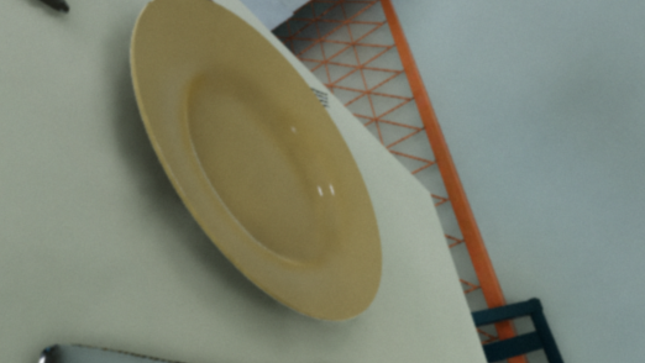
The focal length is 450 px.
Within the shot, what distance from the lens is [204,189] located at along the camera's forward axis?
220 mm

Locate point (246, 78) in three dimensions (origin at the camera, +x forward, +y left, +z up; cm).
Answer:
(33.5, 5.1, 7.0)

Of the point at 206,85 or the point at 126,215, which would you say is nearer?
the point at 126,215

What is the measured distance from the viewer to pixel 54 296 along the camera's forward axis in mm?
162

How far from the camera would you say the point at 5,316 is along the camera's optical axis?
14.7 cm

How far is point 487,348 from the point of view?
0.728 metres

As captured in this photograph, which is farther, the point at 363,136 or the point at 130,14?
the point at 363,136

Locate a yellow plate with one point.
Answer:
(308,188)

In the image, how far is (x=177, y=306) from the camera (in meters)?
0.201

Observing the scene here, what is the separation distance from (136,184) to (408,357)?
0.265m

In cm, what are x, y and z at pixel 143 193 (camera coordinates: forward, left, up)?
(22.0, 8.2, -0.8)

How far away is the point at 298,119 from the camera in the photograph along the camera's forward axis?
37.0 centimetres

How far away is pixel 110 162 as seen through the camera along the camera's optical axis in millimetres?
214

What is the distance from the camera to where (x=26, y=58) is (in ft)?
0.680

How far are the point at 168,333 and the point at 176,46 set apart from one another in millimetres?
155

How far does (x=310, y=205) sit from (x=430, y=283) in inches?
9.41

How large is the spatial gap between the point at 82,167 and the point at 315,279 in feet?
0.436
